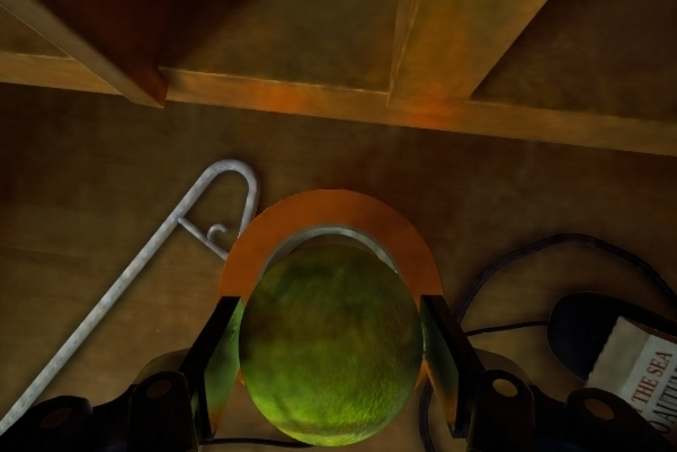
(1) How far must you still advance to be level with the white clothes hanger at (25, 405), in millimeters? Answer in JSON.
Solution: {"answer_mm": 54}
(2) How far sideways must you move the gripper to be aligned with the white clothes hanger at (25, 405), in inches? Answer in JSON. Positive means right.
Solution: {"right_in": -7.3}
